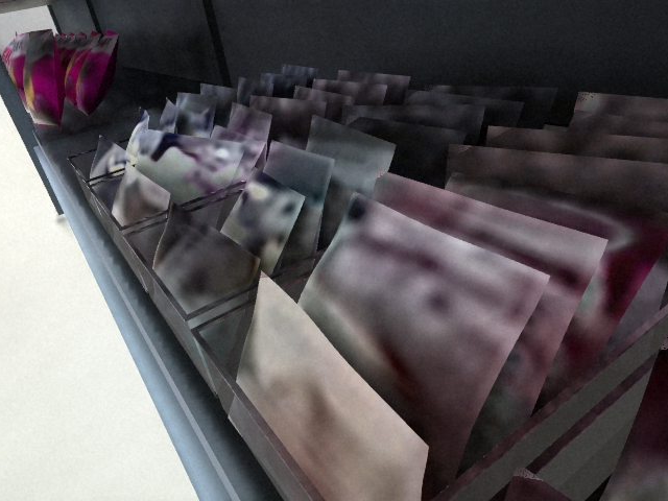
Q1. Give me the depth of the spot at pixel (526,183). Round it. Write numbers in words.
A1. Nine inches.

Q2. Guess how far the spot at pixel (351,445) is from the lens. Round it. Write numbers in words.
A2. Six inches.

Q3. Please report the distance between the lens and the spot at pixel (257,368). Round it. Write numbers in words.
A3. Seven inches.

Q4. I want to know how far the spot at pixel (533,209) is from the camera. Round it. Write numbers in words.
A4. Eight inches.

Q5. Estimate the distance that separates the spot at pixel (533,209) and the spot at pixel (257,368). Round it. Write numbers in words.
A5. Five inches.

Q6. At what distance from the camera does the spot at pixel (269,311) appear? Round it. Write numbers in words.
A6. Eight inches.

Q7. The spot at pixel (323,303) and the spot at pixel (103,427): which one is nearer to the camera?
A7. The spot at pixel (323,303).

Q8. Estimate the distance that separates the spot at pixel (323,303) and the spot at pixel (269,311). Round it. Write numbers in words.
A8. One inch.

